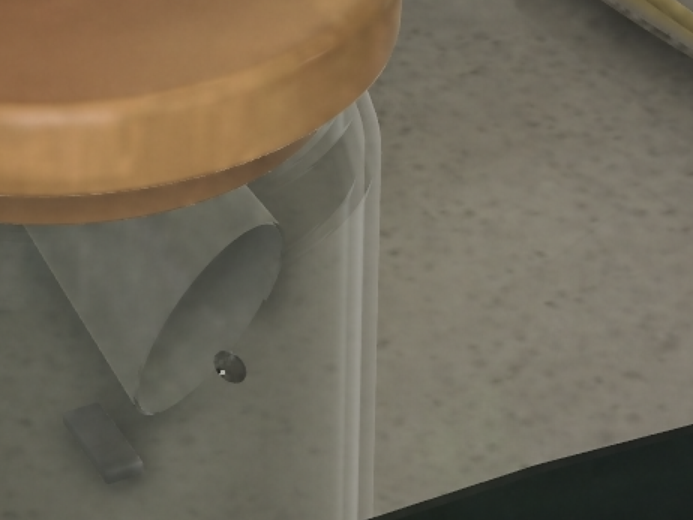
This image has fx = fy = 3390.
[request] What distance is there between the point at (278, 27) and the point at (213, 9)? Report lengths in mm. Just the number.
[reply] 13
[request] Camera-wise, the point at (213, 9) or the point at (389, 514), which is closer?
[reply] point at (389, 514)
[request] If I drew a straight line from the point at (159, 140) to the point at (0, 77), how long would it be? Report lengths in mm. Just the number.
[reply] 28
[request] How far apart, point to point, are the point at (260, 36) and the point at (27, 171)? Report lengths in mm. Just the number.
[reply] 46
